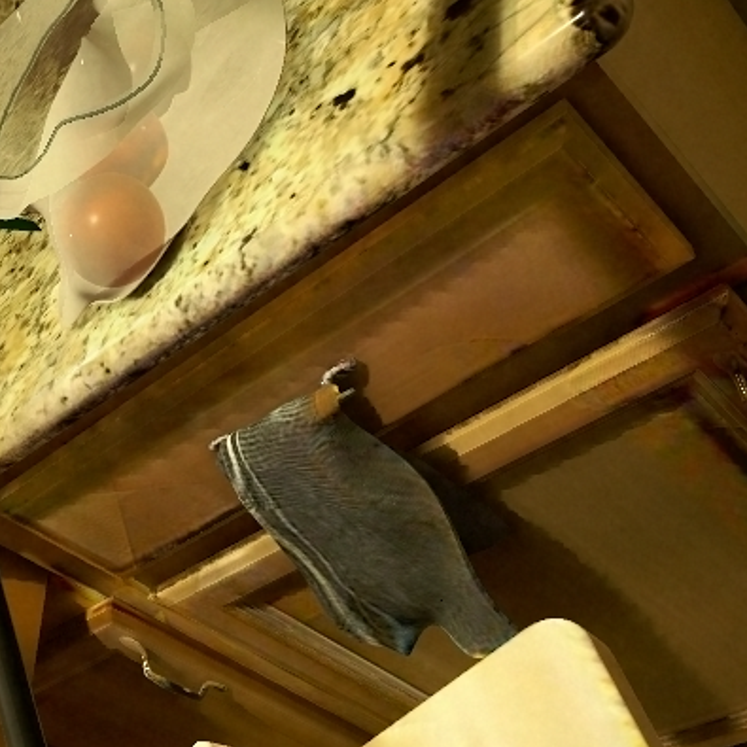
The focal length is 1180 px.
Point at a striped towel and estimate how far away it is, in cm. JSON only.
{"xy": [295, 468], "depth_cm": 74.5}
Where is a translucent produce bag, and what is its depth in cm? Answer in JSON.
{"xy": [118, 171], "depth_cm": 67.8}
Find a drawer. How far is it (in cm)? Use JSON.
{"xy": [375, 318], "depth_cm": 70.8}
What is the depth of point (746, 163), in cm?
83.1
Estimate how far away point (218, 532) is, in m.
0.935
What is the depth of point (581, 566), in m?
0.925
